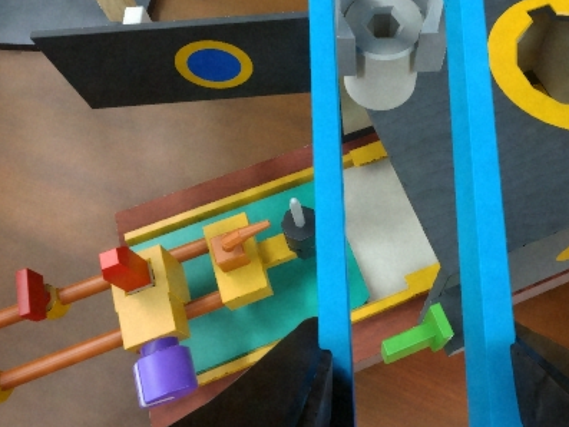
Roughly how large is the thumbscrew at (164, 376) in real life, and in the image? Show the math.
True size ≈ 2.9 cm
Edges: (155, 339), (171, 402)
Apparent size = √((171 − 155)² + (402 − 339)²) = 65 px
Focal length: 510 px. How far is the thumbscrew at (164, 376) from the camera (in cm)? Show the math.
Distance = focal length × true size / apparent size = 510 × 2.9 / 65 = 22.8 cm
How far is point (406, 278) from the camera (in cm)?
29.1
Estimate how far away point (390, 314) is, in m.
0.292
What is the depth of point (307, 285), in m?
0.297
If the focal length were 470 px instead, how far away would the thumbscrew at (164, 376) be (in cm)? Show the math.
Distance = focal length × true size / apparent size = 470 × 2.9 / 65 = 21.0 cm
